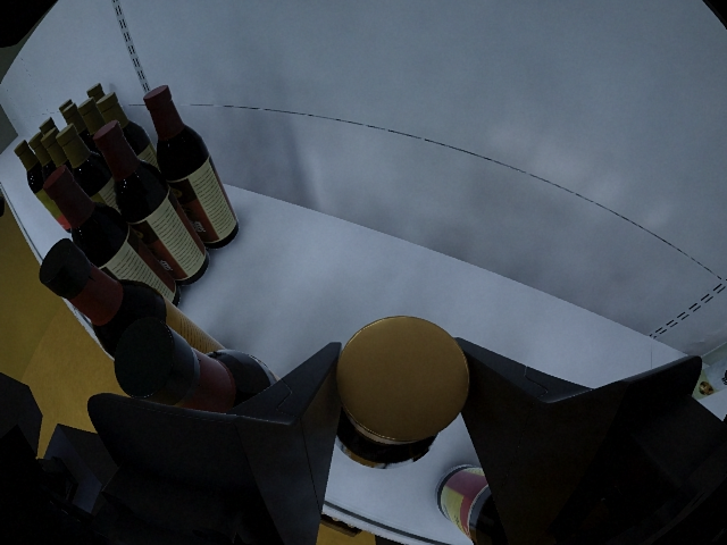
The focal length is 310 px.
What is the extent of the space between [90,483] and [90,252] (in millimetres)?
320

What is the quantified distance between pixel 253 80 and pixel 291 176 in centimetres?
15.2

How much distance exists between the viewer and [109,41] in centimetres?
28.5

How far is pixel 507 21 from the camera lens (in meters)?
0.157

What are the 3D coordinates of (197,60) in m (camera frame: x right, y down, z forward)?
(-0.216, -0.275, 0.291)

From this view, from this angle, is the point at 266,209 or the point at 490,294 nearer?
the point at 490,294

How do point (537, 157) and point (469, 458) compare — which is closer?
point (537, 157)

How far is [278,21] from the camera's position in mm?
223

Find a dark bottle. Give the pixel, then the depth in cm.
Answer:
[209, 209], 36.2 cm

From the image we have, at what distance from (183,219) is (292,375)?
345 mm

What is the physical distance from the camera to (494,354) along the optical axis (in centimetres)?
8.1

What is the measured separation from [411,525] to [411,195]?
0.367 metres

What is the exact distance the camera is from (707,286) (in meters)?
0.209

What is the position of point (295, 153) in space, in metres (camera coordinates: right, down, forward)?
(-0.088, -0.155, 0.374)

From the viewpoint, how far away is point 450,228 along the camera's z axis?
36.8 cm

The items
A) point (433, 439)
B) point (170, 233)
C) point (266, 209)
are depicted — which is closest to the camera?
point (433, 439)

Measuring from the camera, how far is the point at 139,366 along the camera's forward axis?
0.090 m

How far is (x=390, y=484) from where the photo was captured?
261 millimetres
